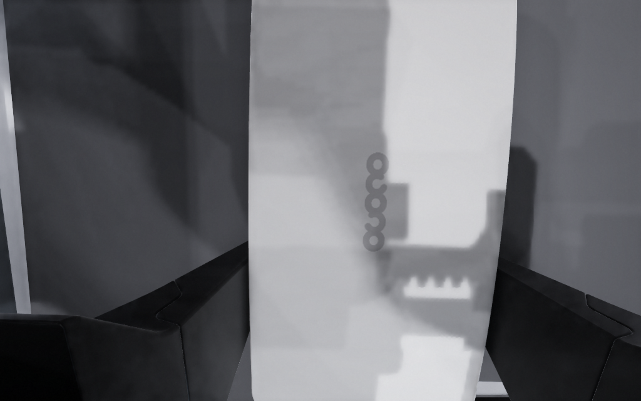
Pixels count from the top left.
Pick the farther one: the surface at (215, 220) or the surface at (260, 220).
Answer:
Measured from the camera, the farther of the surface at (215, 220) and the surface at (260, 220) is the surface at (215, 220).
Which is the more distant of the surface at (143, 84) and the surface at (337, 134)?
Answer:
Looking at the surface at (143, 84) and the surface at (337, 134), the one further back is the surface at (143, 84).
For this image, determine the depth of the surface at (87, 130).
Answer:
The surface at (87, 130) has a depth from the camera of 0.137 meters.
I need to know: is the surface at (226, 105) over 0.08 meters from the camera? Return a boolean.
Answer:
true
i need the depth for the surface at (12, 11)
Answer:
Relative to the camera, the surface at (12, 11) sits at a depth of 0.131 meters.
